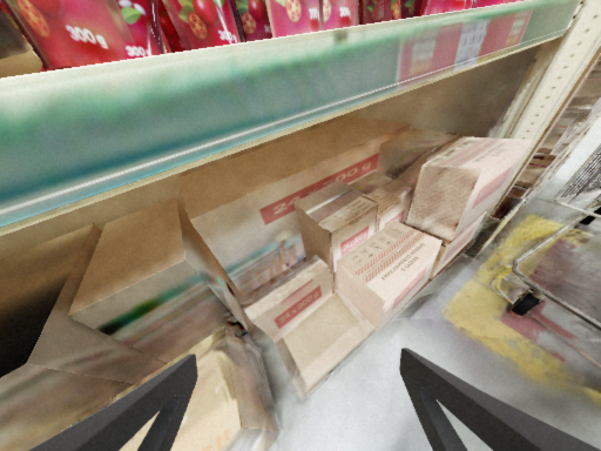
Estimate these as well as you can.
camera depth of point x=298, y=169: 66.5 centimetres.
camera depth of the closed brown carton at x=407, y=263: 57.7 centimetres.
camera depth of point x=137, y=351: 58.4 centimetres.
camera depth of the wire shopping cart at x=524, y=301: 67.9 centimetres.
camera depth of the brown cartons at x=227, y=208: 57.2 centimetres.
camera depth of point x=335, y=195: 67.1 centimetres.
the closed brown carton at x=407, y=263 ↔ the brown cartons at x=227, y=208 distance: 58.6 centimetres.
